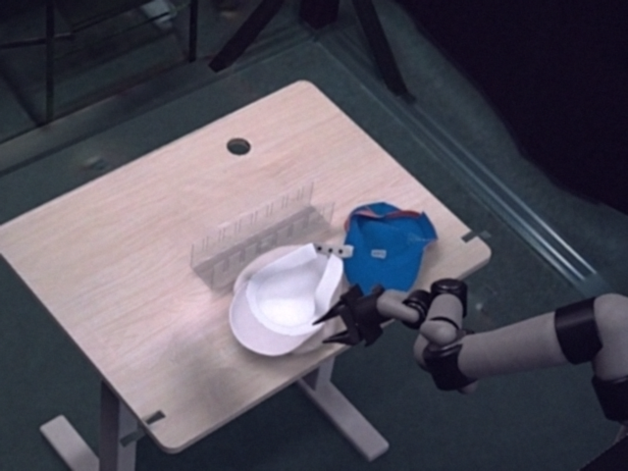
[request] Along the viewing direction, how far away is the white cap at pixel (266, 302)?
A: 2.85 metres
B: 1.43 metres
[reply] A
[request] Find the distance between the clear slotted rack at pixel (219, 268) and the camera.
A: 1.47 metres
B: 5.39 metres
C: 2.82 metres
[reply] C
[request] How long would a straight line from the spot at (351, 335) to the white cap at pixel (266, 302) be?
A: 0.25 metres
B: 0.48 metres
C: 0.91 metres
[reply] A
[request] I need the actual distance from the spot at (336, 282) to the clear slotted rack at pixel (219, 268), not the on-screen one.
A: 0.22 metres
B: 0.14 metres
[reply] A
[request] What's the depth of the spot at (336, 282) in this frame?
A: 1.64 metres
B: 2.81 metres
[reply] B
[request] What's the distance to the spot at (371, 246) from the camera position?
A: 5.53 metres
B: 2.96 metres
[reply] B
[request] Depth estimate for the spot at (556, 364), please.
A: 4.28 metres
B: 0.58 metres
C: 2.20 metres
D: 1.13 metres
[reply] C
